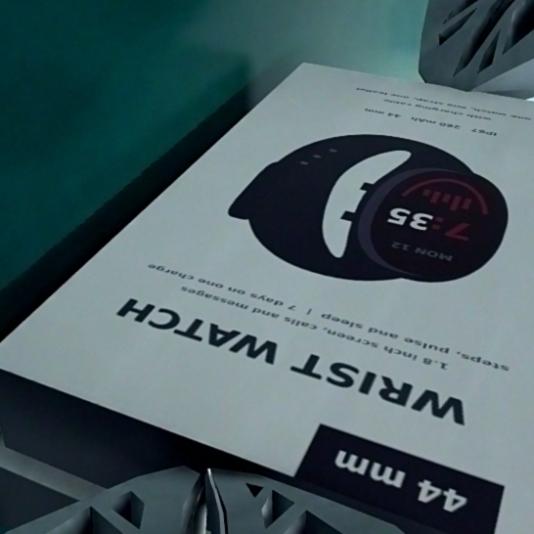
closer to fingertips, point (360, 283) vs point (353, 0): point (360, 283)
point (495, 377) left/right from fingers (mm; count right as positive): 50
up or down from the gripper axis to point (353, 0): up
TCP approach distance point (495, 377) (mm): 11
